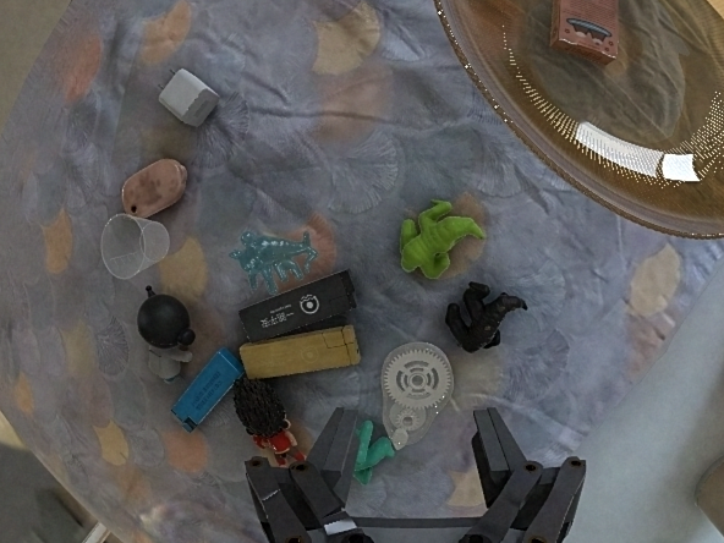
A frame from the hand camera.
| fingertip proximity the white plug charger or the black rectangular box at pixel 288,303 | the black rectangular box |
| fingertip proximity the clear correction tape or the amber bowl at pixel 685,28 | the clear correction tape |
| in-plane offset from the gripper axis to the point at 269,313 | left 9.3 cm, up 5.2 cm |
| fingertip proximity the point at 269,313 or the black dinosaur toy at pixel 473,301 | the black dinosaur toy at pixel 473,301 |
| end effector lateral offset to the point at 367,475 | left 3.4 cm |
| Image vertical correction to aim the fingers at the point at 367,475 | down |
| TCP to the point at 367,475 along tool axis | 3.6 cm |
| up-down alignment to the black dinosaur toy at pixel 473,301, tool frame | up 6.1 cm |
